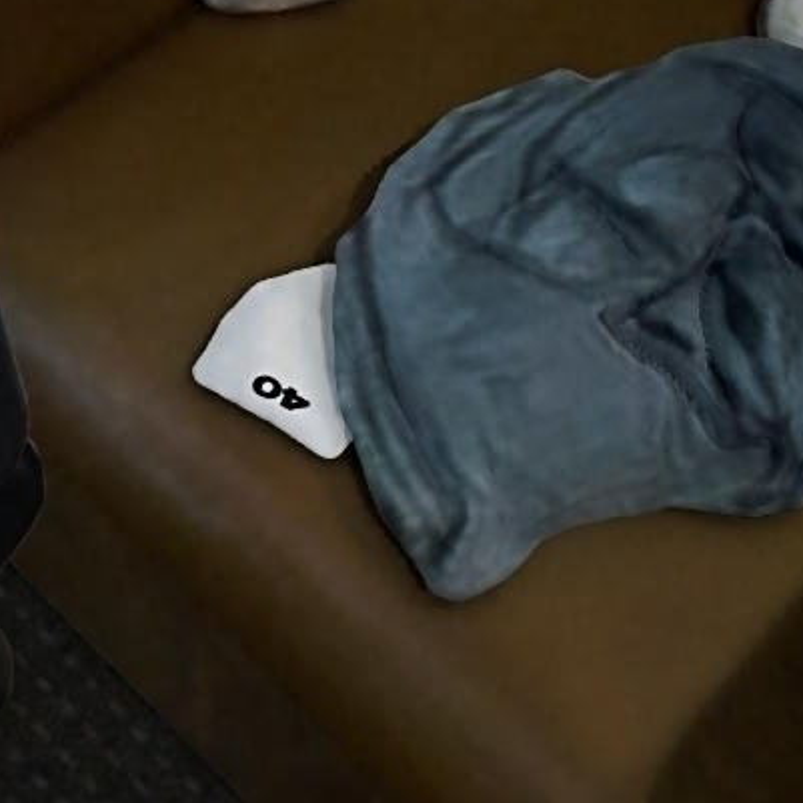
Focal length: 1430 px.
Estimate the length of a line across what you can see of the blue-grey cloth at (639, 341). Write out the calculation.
Real span ≈ 22.3 cm
Edges: (566, 70), (684, 508)
Span in the image = √((684 - 566)² + (508 - 70)²) = 454 px
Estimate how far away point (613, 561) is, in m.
0.632
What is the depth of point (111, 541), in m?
0.720
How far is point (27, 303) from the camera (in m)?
0.694
